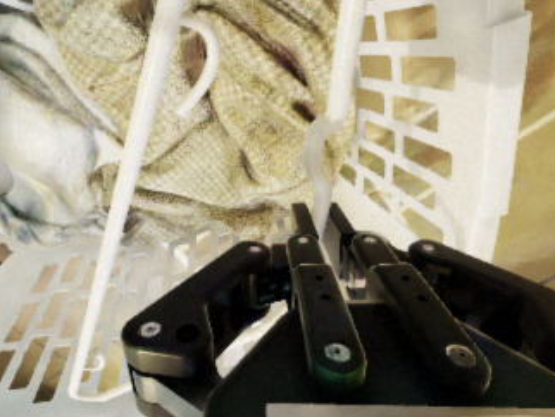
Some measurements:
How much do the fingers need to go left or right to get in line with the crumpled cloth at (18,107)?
left 0.262 meters
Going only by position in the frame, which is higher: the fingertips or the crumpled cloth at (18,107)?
the crumpled cloth at (18,107)
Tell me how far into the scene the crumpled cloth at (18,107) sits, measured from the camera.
about 0.346 meters
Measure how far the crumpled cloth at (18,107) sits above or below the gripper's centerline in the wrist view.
up 0.027 meters
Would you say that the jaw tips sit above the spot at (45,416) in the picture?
yes
